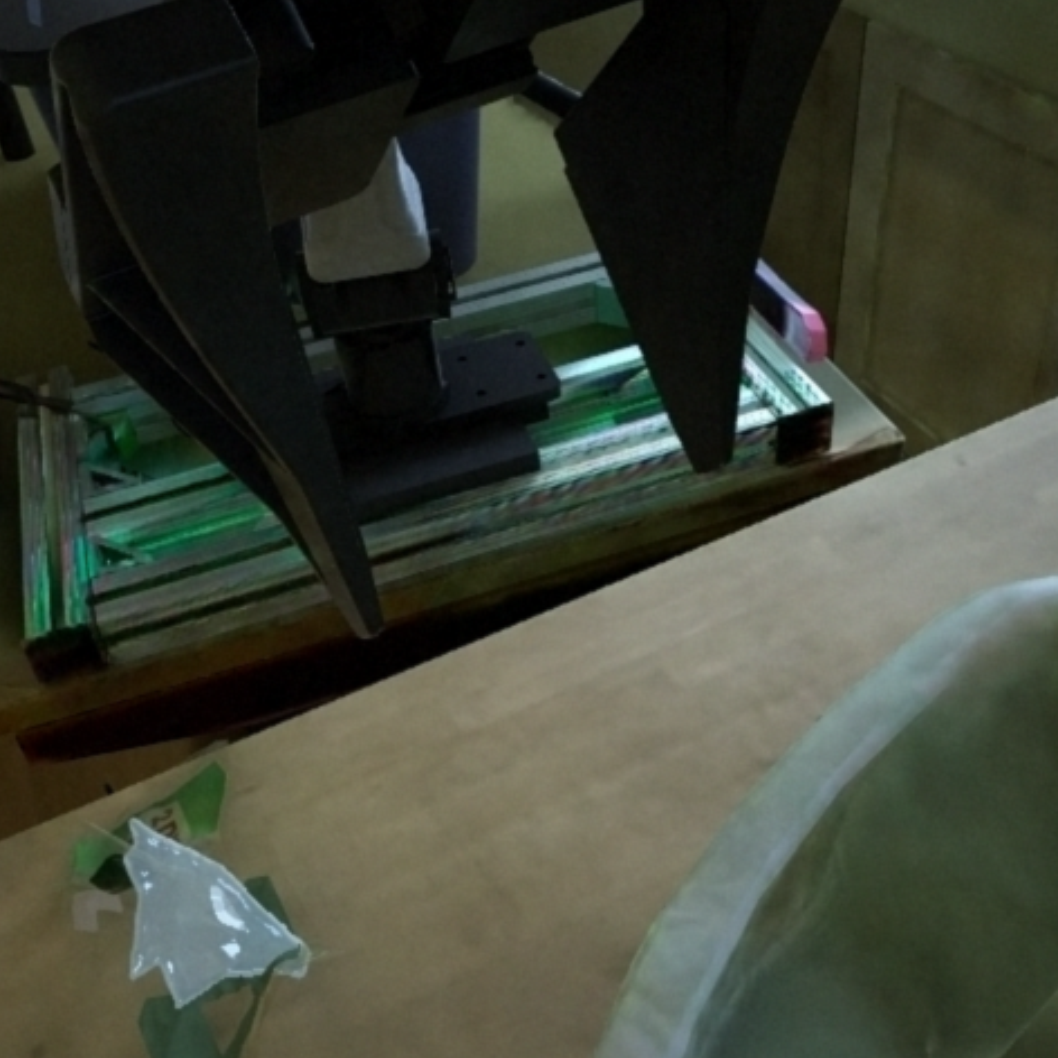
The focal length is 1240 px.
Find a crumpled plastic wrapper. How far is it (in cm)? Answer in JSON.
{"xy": [214, 870], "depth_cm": 41.4}
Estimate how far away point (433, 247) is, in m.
0.684
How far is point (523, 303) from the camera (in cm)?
91.2
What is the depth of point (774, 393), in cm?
78.8
